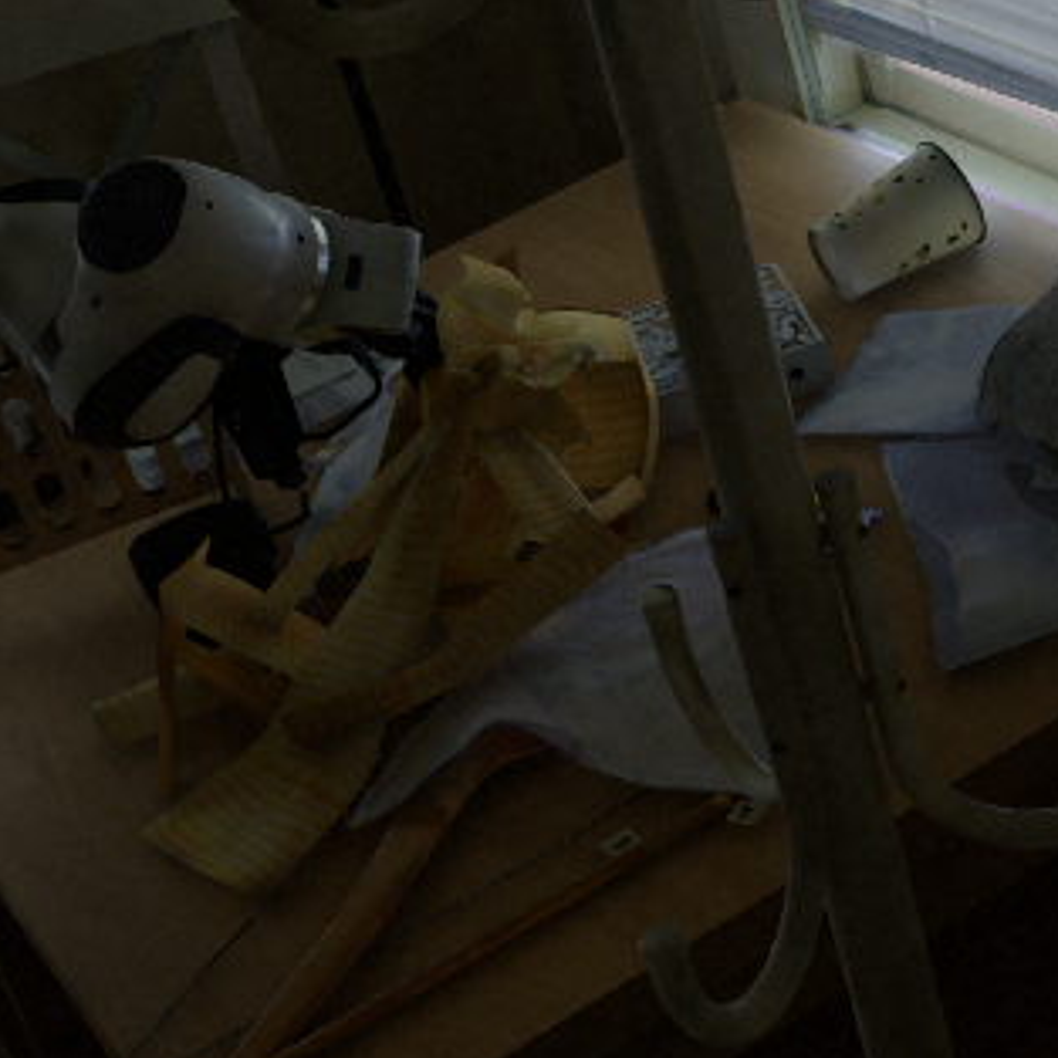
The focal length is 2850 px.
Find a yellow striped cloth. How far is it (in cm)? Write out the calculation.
Pixel: (552, 387)
Edges: (149, 841), (625, 318)
Span in pixels = sqrt((625 - 149)^2 + (841 - 318)^2) = 707 px
Physical span: about 46.2 cm
Distance from the camera = focal length * physical span / span in pixels = 2850 * 46.2 / 707 = 186.2 cm
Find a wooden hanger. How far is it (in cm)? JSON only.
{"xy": [261, 1049], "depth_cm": 152.6}
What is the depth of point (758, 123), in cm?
240.9
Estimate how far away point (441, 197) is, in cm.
317.7
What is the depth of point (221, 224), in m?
1.613
